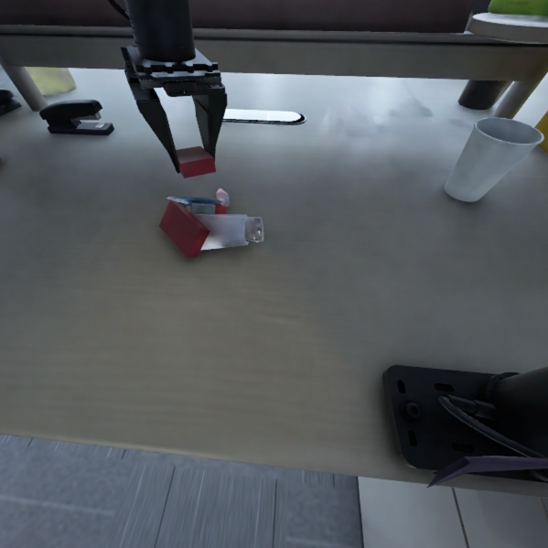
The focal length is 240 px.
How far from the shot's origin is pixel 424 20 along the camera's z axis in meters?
0.398

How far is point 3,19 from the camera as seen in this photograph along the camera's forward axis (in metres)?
0.421

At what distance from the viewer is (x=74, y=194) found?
36.3 cm

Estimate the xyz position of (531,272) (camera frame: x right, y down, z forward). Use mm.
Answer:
(306, -1, 297)

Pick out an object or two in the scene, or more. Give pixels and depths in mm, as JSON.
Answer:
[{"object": "black stapler", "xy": [65, 117], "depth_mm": 452}, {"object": "red staple box", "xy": [188, 160], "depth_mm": 279}, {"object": "flat white slab", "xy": [259, 115], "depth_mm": 535}, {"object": "white tube", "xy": [229, 225], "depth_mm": 282}, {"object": "white cup", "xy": [514, 137], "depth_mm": 338}]

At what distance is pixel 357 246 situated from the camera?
1.030 feet

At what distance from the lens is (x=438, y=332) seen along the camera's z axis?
24.7cm

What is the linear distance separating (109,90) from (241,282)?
28.37 inches

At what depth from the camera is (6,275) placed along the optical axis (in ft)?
0.889

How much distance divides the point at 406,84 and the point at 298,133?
16.82 inches

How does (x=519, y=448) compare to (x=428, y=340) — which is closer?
(x=519, y=448)

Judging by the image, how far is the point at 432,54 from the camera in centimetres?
42.4

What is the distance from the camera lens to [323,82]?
0.677 m

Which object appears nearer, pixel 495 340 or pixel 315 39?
pixel 495 340

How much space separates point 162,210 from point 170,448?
0.961ft

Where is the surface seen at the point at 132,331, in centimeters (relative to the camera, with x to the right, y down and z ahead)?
(-14.4, 5.9, 23.6)

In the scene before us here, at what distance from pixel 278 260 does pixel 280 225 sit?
0.205ft

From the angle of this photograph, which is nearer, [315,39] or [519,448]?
[519,448]
